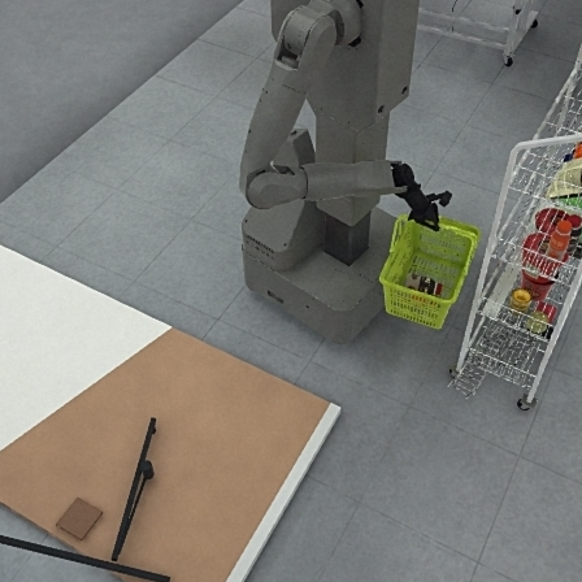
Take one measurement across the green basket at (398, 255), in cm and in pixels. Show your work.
True size ≈ 36.4 cm
Edges: (409, 319), (441, 217)
Apparent size = √((441 - 409)² + (319 - 217)²) = 107 px
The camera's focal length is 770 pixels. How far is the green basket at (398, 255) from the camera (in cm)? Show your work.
Depth = focal length · true size / apparent size = 770 · 36.4 / 107 = 261.9 cm
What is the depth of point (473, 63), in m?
4.095
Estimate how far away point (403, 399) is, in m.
2.672
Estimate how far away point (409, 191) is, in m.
2.333
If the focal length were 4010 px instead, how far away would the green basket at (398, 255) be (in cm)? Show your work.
Depth = focal length · true size / apparent size = 4010 · 36.4 / 107 = 1364.1 cm
